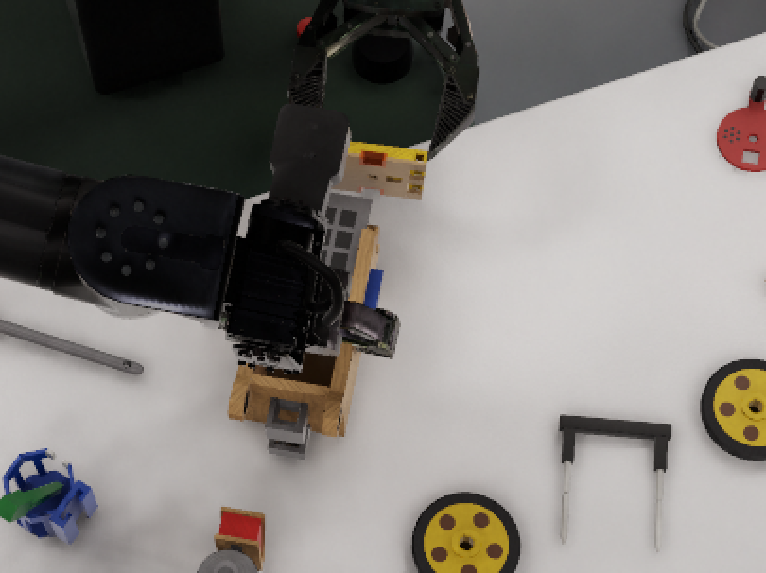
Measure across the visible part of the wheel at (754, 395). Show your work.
True size ≈ 8.0 cm
Endpoints: (754, 359), (754, 461)
Apparent size = 461 - 359 = 102 px
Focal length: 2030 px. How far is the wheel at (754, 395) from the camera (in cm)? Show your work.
Distance from the camera = focal length × true size / apparent size = 2030 × 8.0 / 102 = 159.2 cm
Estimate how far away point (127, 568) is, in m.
1.502
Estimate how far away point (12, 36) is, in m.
2.256
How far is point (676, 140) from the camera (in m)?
1.648
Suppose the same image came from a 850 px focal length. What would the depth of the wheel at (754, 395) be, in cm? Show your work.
Distance from the camera = focal length × true size / apparent size = 850 × 8.0 / 102 = 66.7 cm
